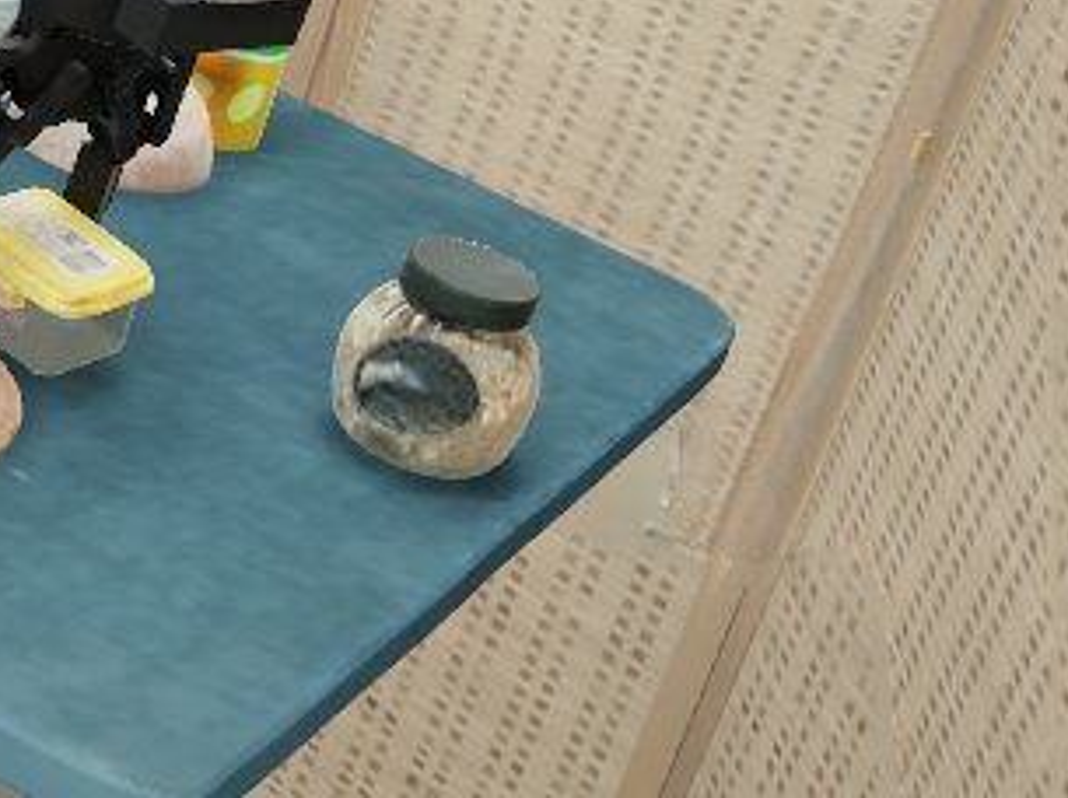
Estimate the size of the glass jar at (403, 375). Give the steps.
Physical size ≈ 9.3 cm
Edge pixels: (336, 352), (528, 419)
Apparent size = sqrt((528 - 336)^2 + (419 - 352)^2) = 203 px
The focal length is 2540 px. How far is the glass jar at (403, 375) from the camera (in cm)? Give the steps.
Distance from the camera = focal length * physical size / apparent size = 2540 * 9.3 / 203 = 116.4 cm
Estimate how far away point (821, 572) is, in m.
1.628
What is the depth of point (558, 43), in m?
1.753
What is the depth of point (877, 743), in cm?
152.6
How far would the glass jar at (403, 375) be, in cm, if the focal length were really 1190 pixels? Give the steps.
Distance from the camera = focal length * physical size / apparent size = 1190 * 9.3 / 203 = 54.5 cm
